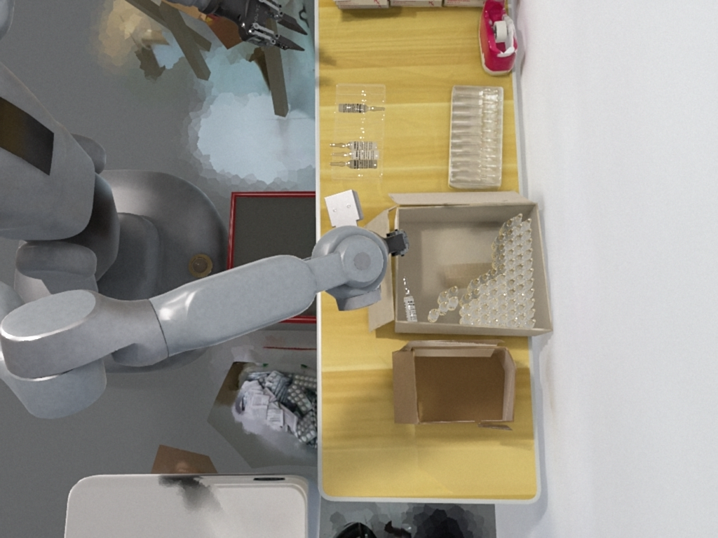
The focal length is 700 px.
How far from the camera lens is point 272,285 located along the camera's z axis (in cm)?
80.7

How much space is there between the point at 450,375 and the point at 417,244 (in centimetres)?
25.7

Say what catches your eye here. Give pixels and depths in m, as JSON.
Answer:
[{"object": "clear plastic vial tray", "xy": [356, 122], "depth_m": 1.399}, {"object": "tape dispenser", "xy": [496, 56], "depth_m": 1.367}, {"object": "small brown cardboard box", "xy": [454, 386], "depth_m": 1.294}]

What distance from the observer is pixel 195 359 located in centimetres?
200.0

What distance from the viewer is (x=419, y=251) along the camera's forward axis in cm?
134.9

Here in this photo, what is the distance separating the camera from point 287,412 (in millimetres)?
1773

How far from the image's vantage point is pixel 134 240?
1798 millimetres

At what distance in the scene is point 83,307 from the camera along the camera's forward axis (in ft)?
2.408

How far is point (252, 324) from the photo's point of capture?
0.798 m

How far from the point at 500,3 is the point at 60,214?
0.920 m

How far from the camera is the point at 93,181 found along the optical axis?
4.189 feet

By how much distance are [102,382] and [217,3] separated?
692 millimetres

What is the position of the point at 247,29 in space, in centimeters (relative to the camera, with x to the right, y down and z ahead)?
(-19.2, -41.4, 121.2)

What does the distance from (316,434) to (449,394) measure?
2.001 feet

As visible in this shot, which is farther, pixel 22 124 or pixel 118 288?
pixel 118 288

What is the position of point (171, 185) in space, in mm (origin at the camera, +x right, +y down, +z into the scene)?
(-511, -226, 1916)

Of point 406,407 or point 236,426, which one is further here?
point 236,426

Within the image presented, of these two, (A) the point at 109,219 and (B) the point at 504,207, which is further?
(A) the point at 109,219
